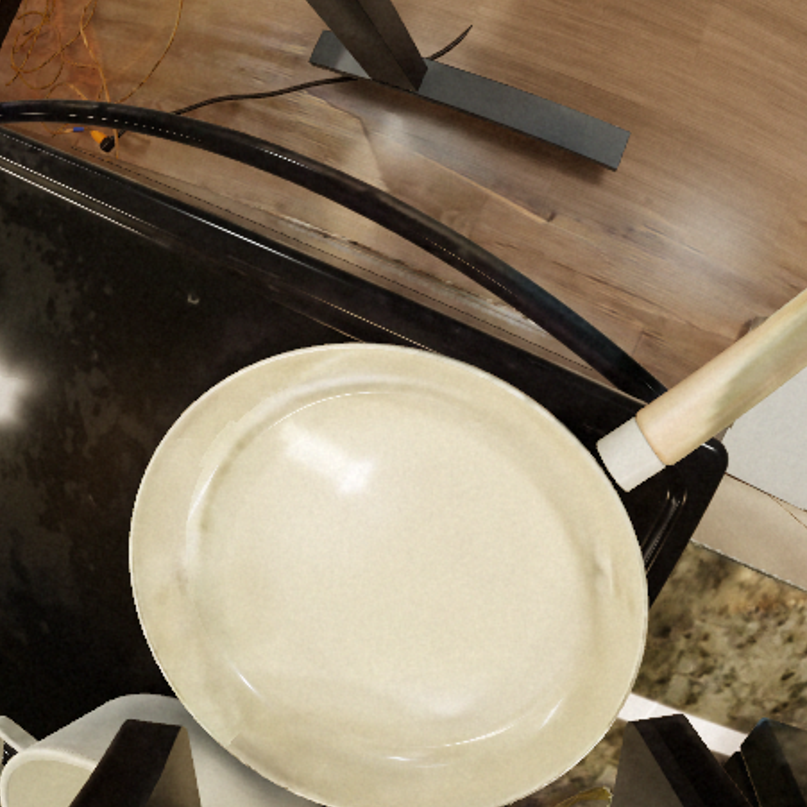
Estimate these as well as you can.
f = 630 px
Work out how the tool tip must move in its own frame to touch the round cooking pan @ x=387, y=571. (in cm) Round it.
Left: 1cm; down: 8cm; forward: 28cm.

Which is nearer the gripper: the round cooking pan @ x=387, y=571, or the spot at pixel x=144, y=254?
The round cooking pan @ x=387, y=571.

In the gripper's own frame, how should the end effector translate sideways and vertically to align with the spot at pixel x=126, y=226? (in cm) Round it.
Left: 19cm; up: 14cm.

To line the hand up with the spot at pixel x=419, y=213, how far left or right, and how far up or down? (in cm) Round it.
Right: 1cm; up: 14cm.

